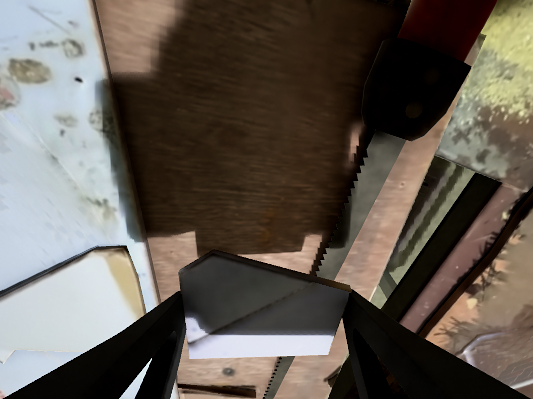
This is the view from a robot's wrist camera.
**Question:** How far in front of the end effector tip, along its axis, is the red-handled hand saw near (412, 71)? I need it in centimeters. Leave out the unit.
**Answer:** 2.5

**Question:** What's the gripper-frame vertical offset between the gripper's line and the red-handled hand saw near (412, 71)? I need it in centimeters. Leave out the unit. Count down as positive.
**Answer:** -8.7

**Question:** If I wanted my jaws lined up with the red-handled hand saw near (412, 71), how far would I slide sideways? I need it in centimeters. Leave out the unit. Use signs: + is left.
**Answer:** -5.7

